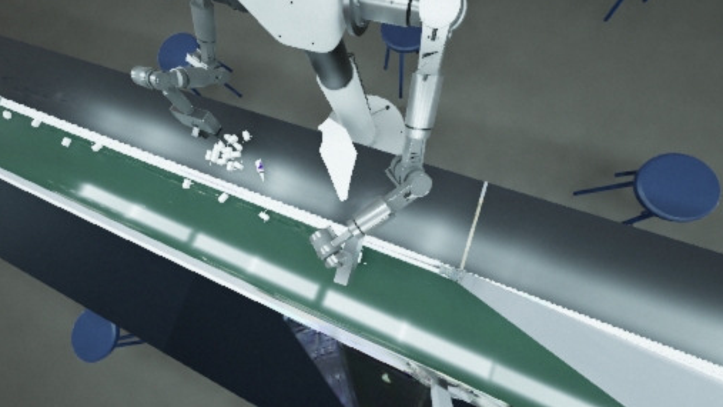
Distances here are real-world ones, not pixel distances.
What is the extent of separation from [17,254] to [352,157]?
176.3 centimetres

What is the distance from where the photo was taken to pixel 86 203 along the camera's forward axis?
55.05 inches

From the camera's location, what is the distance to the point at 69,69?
5.148 ft

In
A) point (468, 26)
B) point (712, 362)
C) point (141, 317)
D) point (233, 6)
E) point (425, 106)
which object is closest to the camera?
point (425, 106)

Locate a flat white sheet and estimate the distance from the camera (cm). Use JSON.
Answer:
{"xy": [342, 164], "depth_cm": 118.3}

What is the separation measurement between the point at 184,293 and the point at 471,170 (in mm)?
1705

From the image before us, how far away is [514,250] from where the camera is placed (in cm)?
101.4

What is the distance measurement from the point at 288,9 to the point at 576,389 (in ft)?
4.62

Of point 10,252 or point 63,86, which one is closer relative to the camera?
point 10,252

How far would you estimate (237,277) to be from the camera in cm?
119.1

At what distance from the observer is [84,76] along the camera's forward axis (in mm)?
1539

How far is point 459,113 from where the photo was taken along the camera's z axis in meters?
1.90

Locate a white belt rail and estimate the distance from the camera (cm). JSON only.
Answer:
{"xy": [103, 142], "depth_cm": 143.8}

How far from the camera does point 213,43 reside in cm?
108.8

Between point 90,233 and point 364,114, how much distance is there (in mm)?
1436

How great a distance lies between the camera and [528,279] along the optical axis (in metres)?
0.99

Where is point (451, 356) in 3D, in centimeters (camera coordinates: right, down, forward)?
(31.8, 53.8, 99.7)

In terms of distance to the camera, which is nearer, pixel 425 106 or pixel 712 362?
pixel 425 106

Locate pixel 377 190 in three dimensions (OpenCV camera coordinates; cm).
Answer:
(6.5, -5.2, 114.1)
